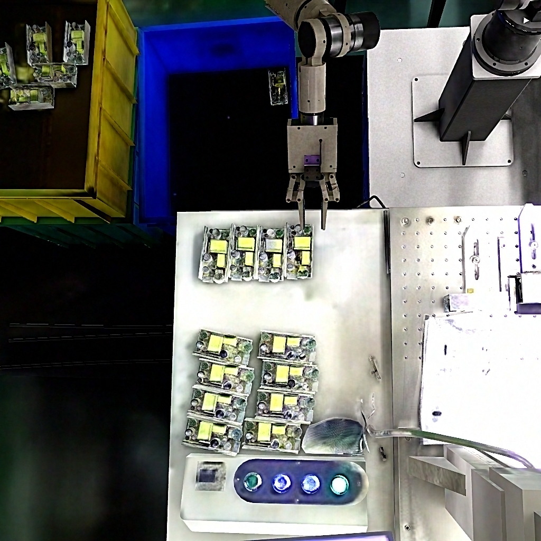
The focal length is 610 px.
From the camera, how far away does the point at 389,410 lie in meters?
1.097

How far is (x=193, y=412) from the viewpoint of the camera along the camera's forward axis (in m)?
1.103

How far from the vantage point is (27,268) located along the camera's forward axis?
1986 mm

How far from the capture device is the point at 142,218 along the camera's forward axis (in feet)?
5.066

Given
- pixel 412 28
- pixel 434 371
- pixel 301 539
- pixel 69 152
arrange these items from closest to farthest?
1. pixel 301 539
2. pixel 434 371
3. pixel 69 152
4. pixel 412 28

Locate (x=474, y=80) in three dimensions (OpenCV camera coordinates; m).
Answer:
(0.421, -0.394, 1.256)

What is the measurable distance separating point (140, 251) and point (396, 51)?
3.227 ft

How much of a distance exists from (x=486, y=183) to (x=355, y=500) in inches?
37.39

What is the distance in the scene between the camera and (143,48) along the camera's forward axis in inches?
63.41

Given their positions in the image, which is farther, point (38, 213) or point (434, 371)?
point (38, 213)

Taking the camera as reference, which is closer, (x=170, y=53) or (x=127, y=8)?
(x=170, y=53)

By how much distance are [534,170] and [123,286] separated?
125.9 cm

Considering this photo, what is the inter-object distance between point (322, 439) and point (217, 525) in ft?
0.765

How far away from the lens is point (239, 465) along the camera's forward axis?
1.060 metres

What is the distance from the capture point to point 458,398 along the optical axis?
3.523 feet

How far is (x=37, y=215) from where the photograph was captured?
5.112 ft

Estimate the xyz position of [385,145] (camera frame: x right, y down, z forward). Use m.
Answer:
(0.312, -0.337, 1.639)

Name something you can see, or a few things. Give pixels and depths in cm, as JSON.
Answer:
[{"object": "circuit boards", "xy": [73, 48], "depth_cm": 146.8}, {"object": "blue crate", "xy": [182, 50], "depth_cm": 171.2}, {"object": "yellow crate", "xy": [114, 24], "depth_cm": 143.4}]
